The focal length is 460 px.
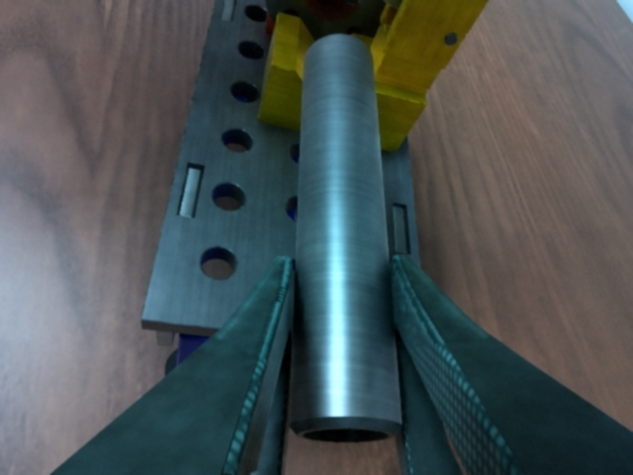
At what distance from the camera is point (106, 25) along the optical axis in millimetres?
292

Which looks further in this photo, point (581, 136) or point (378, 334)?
point (581, 136)

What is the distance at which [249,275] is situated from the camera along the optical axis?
0.137m

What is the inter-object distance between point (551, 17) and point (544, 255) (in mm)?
298

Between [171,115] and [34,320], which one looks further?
[171,115]

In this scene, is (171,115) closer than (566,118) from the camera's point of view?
Yes

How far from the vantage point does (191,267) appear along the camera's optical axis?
0.437 feet

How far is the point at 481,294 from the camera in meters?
0.269

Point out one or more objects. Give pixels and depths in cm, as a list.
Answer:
- pipe (346,315): 8.3 cm

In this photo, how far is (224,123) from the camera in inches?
6.41

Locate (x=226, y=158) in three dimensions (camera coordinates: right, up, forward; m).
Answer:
(-0.030, 0.026, 0.156)

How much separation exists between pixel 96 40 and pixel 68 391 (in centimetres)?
20.9

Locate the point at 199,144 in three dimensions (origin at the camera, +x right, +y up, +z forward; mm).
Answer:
(-39, 31, 155)

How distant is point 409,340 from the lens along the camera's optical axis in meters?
0.077

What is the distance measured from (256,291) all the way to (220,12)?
15.5 cm

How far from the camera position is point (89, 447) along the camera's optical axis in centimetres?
4.3

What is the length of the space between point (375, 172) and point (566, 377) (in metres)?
0.219

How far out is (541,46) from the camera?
0.430 m
